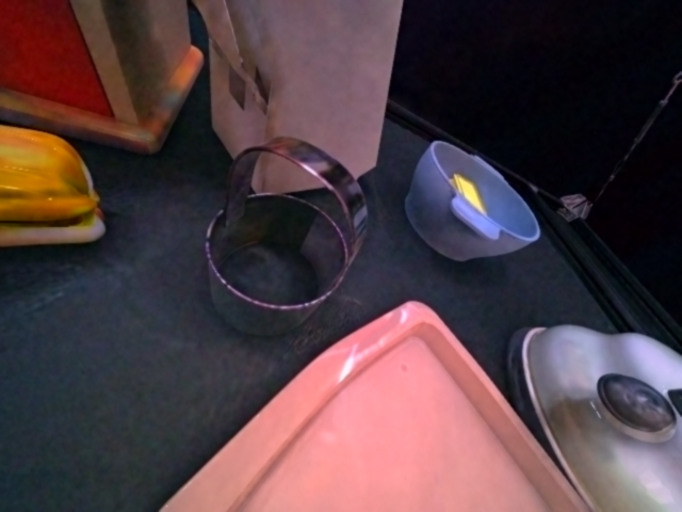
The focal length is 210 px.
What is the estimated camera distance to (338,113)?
11.8cm

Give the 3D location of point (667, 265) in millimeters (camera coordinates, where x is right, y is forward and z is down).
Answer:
(588, 383, 16)

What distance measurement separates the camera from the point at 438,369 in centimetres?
12.6

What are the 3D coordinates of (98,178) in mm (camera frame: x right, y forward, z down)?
(-121, 106, -38)

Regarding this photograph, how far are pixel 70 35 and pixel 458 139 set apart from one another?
1.529 feet

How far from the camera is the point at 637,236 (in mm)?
413

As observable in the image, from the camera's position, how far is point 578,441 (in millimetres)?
110

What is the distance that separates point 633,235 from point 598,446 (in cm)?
56.2

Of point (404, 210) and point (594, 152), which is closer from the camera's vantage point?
point (404, 210)

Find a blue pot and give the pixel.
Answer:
(490, 236)

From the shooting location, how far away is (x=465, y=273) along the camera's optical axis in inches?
7.77

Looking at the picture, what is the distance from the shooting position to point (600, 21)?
10.63 inches

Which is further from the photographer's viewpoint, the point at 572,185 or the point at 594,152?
the point at 572,185

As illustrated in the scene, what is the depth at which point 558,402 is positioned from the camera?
4.73 inches

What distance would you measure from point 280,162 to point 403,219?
125mm

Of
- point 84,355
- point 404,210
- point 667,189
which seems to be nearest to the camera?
point 84,355

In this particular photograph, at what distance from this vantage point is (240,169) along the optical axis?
69 millimetres

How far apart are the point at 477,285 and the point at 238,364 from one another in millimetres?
201
